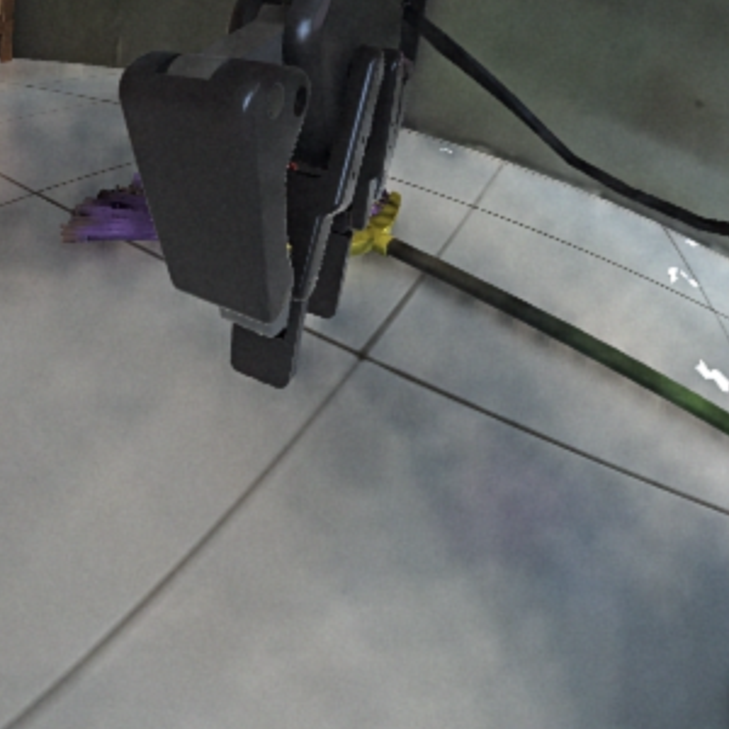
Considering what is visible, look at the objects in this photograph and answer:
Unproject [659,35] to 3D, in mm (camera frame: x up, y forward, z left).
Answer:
(625, 641, -654)

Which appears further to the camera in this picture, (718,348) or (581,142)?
(581,142)

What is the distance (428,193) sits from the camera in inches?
24.32

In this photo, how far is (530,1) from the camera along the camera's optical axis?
0.71m

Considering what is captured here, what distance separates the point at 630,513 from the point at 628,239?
610 millimetres

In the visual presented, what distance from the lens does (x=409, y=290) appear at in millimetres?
392

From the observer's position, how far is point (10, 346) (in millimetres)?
230

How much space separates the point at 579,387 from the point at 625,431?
5.2cm

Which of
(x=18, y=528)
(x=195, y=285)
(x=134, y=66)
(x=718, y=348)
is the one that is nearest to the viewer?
(x=134, y=66)

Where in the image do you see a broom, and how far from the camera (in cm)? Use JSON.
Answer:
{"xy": [543, 324], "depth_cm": 37.0}

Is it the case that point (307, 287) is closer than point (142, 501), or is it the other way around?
point (307, 287)

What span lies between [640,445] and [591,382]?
0.07 m

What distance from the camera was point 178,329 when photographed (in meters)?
0.29

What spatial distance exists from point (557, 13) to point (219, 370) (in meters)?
0.98

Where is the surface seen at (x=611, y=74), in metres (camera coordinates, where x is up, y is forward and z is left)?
(0.570, 0.735, -0.551)

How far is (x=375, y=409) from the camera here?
276 millimetres

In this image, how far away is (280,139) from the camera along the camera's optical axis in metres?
0.07

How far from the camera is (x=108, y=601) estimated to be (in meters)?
0.15
